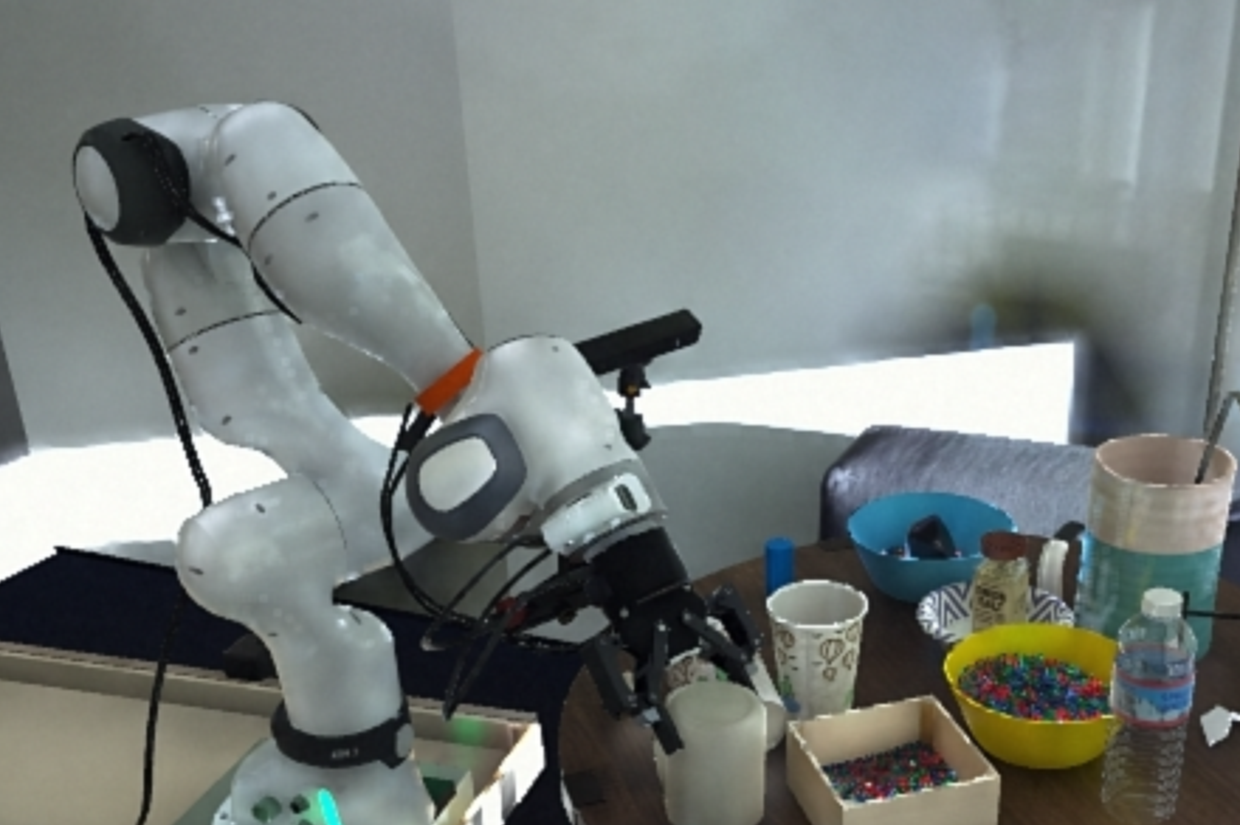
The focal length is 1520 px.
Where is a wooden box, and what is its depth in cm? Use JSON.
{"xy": [880, 730], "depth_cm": 128.8}
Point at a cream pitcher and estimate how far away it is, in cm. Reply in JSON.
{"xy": [725, 730], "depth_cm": 115.5}
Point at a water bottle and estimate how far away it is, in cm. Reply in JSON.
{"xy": [1154, 705], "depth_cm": 117.1}
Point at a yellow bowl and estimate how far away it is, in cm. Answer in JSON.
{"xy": [1018, 708], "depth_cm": 134.8}
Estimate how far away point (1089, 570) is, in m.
1.446
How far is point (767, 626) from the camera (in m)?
1.532
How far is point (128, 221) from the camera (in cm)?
125.5
